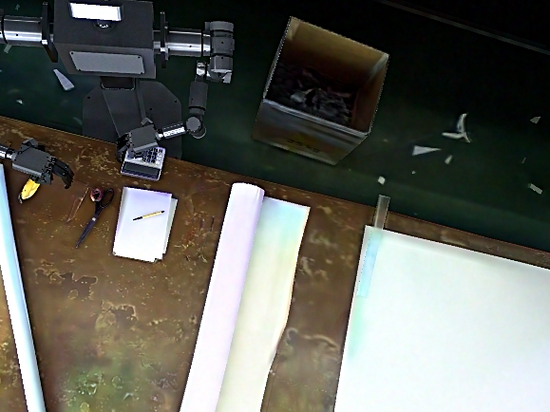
The paper sheet near (132, 242) has a width of 21 cm.
The brown cardboard box and the scissors differ in depth, and the closer of them is the scissors.
The direct distance between the scissors near (101, 197) and the paper sheet near (132, 242) works out to 23 cm.
The breadth of the brown cardboard box is about 64 cm.
The depth at the short pale ruler is 233 cm.
